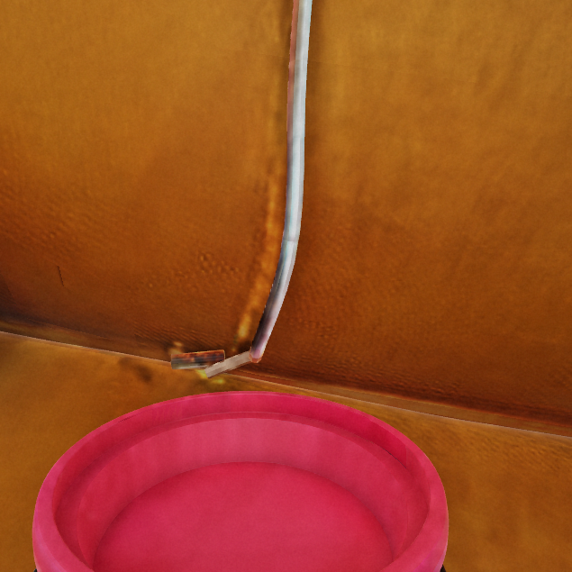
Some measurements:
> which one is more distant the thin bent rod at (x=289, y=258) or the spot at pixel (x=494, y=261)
the spot at pixel (x=494, y=261)
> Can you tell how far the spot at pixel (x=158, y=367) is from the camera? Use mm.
187 mm
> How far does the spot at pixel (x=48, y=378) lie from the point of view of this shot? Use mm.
179 mm
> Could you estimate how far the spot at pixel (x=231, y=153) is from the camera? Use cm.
14.6 cm
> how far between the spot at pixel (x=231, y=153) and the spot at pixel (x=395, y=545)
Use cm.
12.6 cm
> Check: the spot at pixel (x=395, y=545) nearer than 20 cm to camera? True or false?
true
